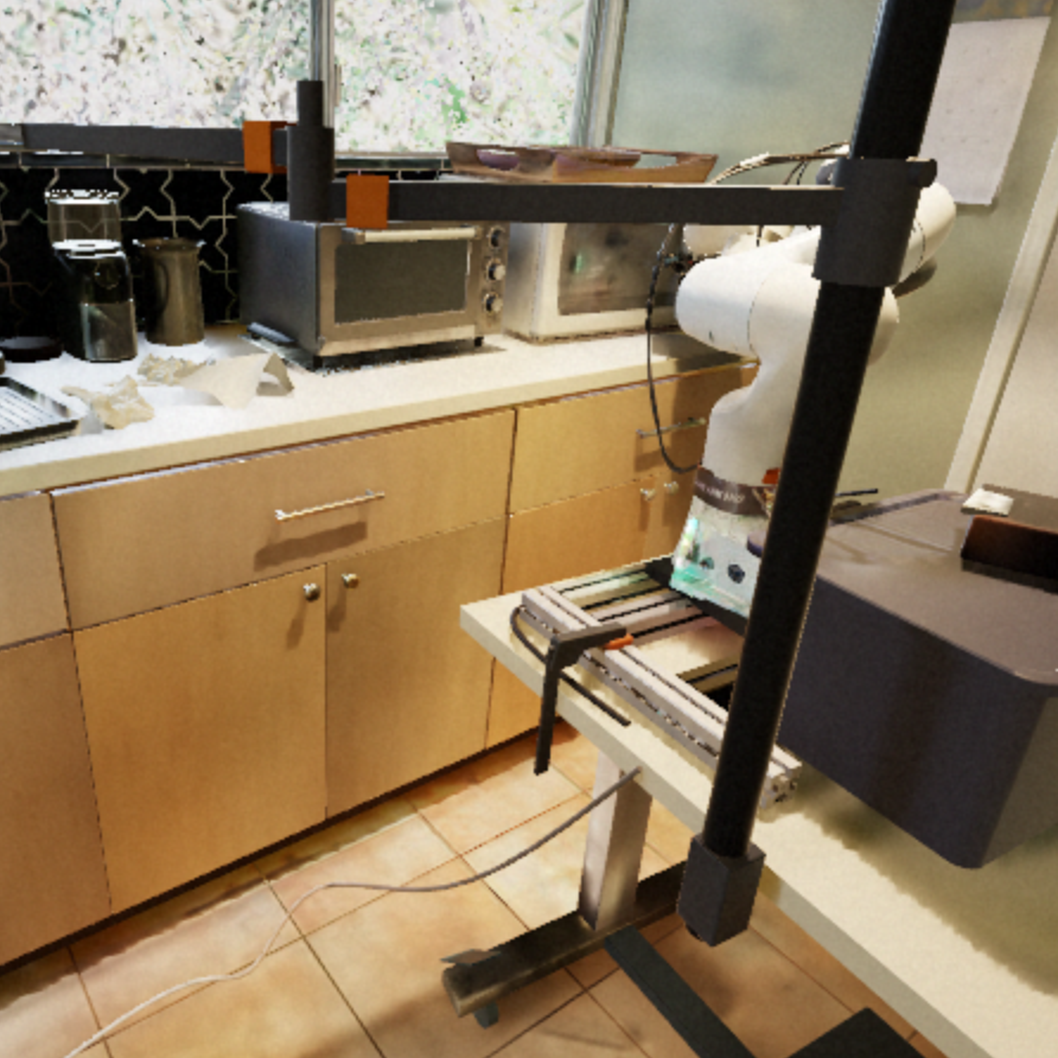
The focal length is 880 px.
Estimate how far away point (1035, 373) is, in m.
1.630
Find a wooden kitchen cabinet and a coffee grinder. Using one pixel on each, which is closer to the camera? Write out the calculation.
Wooden kitchen cabinet: pixel (283, 513), depth ≈ 133.8 cm
Coffee grinder: pixel (98, 314), depth ≈ 150.5 cm
Comparison: 133.8 < 150.5
Closer: wooden kitchen cabinet
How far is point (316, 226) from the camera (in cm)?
143.4
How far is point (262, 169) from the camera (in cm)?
53.0
